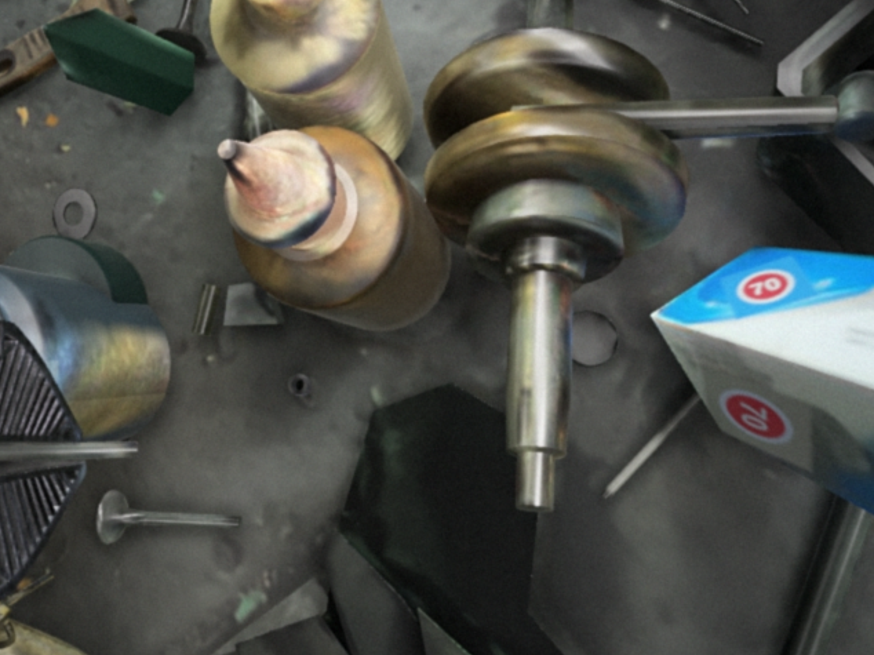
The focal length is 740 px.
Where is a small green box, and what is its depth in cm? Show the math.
Location: (133, 66)
Opposite edges: (103, 92), (132, 25)
Apparent size = √((132 - 103)² + (92 - 25)²) = 73 px
Actual size ≈ 3.0 cm
Depth = focal length × actual size / apparent size = 740 × 3.0 / 73 = 30.4 cm
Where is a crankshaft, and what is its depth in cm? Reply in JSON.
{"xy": [564, 197], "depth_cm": 23.1}
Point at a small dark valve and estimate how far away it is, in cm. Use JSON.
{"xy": [177, 33], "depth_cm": 32.2}
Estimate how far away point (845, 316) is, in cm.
19.5
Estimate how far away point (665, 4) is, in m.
0.297
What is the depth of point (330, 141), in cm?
22.3
